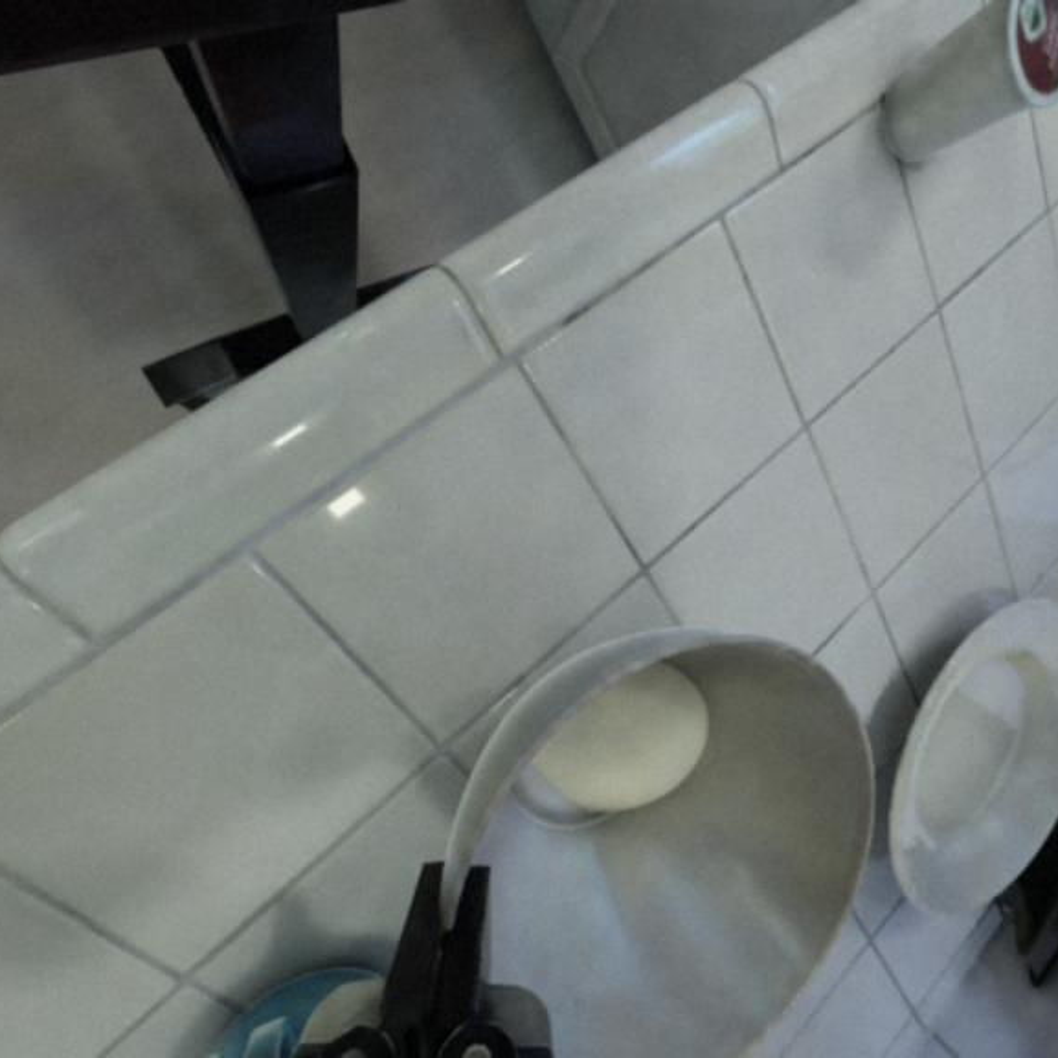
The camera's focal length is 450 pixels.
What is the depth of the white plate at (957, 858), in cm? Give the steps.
Actual size ≈ 20.7 cm
Edges: (929, 914), (1054, 601)
Size in the image = √((1054 − 929)² + (914 − 601)²) = 337 px
Depth = focal length × actual size / size in the image = 450 × 20.7 / 337 = 27.6 cm
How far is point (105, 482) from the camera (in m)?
0.129
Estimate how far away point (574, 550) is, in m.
0.184
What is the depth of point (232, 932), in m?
0.157
